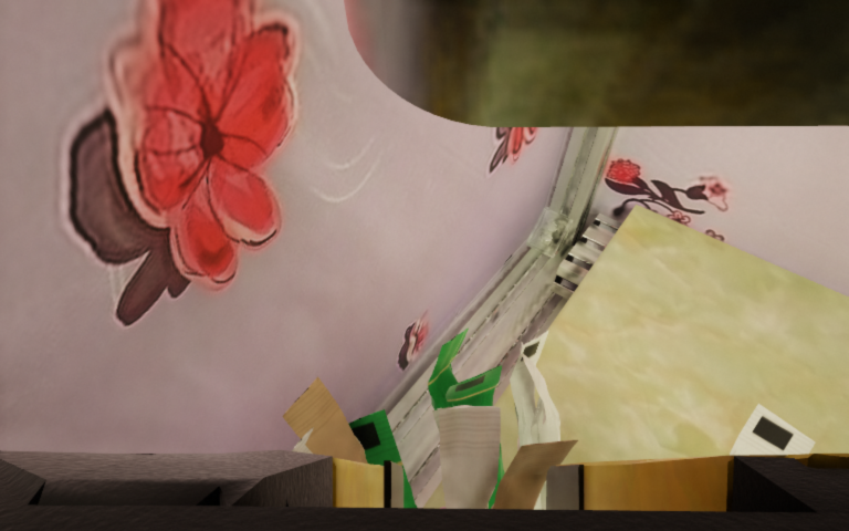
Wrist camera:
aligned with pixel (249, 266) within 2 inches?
No
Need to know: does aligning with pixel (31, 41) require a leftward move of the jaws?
Yes
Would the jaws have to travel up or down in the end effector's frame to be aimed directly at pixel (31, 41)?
Up
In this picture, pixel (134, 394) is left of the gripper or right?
Left
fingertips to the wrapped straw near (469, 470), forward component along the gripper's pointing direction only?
0.8 inches
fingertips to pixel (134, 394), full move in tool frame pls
Left 4.3 inches, down 0.6 inches, forward 4.7 inches
